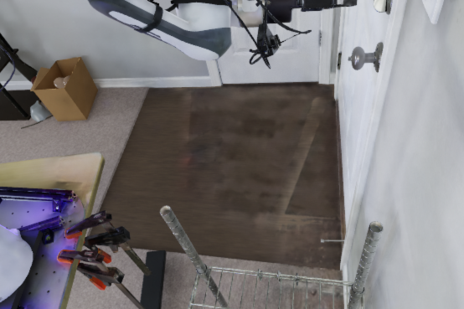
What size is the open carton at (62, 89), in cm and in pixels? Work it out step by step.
Physical size ≈ 38.6 cm
Opposite edges: (51, 66), (79, 120)
Size in the image = √((79 − 51)² + (120 − 66)²) = 61 px
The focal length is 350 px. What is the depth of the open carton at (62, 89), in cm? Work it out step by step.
Depth = focal length × physical size ÷ size in the image = 350 × 38.6 ÷ 61 = 221.5 cm
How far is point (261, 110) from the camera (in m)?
2.07
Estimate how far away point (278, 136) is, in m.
1.92
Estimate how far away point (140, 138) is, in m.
2.08
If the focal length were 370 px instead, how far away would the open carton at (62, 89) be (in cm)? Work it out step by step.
Depth = focal length × physical size ÷ size in the image = 370 × 38.6 ÷ 61 = 234.1 cm
